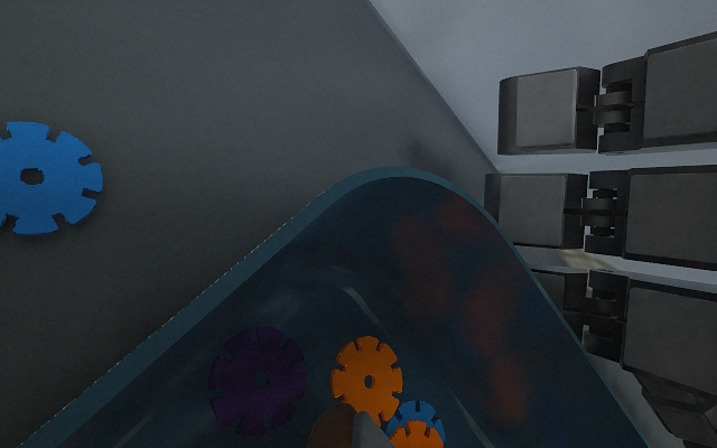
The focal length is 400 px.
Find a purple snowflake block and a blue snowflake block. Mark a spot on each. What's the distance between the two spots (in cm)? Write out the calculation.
Purple snowflake block: at (252, 425), depth ~ 11.8 cm
Blue snowflake block: at (17, 203), depth ~ 10.2 cm
Gap in the image plane ~ 8.6 cm
Depth gap = 11.8 - 10.2 = 1.6 cm
Straight-line distance = sqrt(gap in the image plane**2 + depth gap**2) = sqrt(8.6**2 + 1.6**2) = 8.7 cm
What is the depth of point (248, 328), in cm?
12.8
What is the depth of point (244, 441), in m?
0.12
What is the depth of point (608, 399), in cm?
13.1
